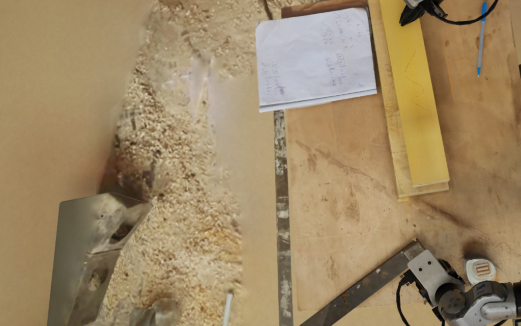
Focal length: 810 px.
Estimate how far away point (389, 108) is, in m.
1.57
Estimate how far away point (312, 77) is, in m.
1.63
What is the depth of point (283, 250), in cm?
160.7
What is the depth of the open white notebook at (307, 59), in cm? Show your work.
Actual size ~ 23.3 cm
Opposite edges: (256, 67), (371, 50)
Size in pixels = sqrt((371 - 256)**2 + (67 - 50)**2) = 116 px
Depth = focal length * actual size / size in pixels = 810 * 23.3 / 116 = 162.7 cm
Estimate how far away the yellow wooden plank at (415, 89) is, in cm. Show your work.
Actual size ~ 6.8 cm
Opposite edges: (396, 93), (432, 87)
Size in pixels = sqrt((432 - 396)**2 + (93 - 87)**2) = 36 px
Depth = focal length * actual size / size in pixels = 810 * 6.8 / 36 = 153.0 cm
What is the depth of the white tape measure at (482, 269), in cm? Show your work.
Actual size ~ 5.2 cm
Opposite edges: (466, 273), (494, 267)
Size in pixels = sqrt((494 - 466)**2 + (273 - 267)**2) = 29 px
Depth = focal length * actual size / size in pixels = 810 * 5.2 / 29 = 145.2 cm
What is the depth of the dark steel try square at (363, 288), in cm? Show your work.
Actual size ~ 3.7 cm
Opposite edges: (357, 281), (369, 296)
Size in pixels = sqrt((369 - 357)**2 + (296 - 281)**2) = 19 px
Depth = focal length * actual size / size in pixels = 810 * 3.7 / 19 = 157.7 cm
